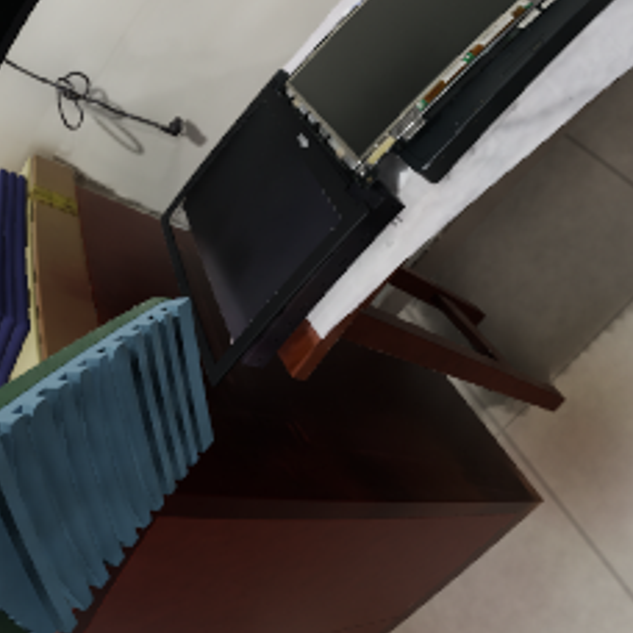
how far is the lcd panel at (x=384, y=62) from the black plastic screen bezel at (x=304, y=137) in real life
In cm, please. Going straight from the black plastic screen bezel at (x=304, y=137) to the lcd panel at (x=384, y=62) covers 12.6 cm.
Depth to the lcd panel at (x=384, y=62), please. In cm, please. From the viewpoint of this photo, the lcd panel at (x=384, y=62) is 59.9 cm away.
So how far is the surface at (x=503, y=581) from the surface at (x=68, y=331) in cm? Taking depth into account, the surface at (x=503, y=581) and the surface at (x=68, y=331) are 99.9 cm apart.
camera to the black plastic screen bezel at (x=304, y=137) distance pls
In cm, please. The depth at the black plastic screen bezel at (x=304, y=137) is 66.3 cm.
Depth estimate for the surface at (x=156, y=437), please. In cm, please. The depth of the surface at (x=156, y=437) is 7.8 cm.
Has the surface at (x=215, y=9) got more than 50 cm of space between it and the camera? yes
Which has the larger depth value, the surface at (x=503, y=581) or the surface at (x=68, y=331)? Looking at the surface at (x=503, y=581) and the surface at (x=68, y=331), the one further back is the surface at (x=503, y=581).
